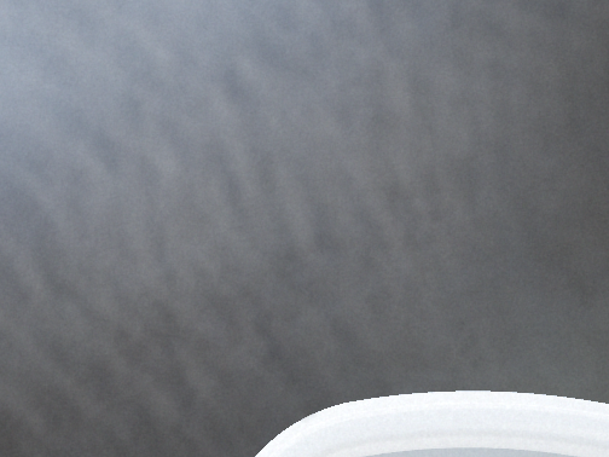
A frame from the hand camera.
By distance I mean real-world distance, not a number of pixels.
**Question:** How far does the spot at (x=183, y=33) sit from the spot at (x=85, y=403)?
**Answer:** 135 mm

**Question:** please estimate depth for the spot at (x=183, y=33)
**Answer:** 308 mm

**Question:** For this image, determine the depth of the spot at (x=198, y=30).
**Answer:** 308 mm

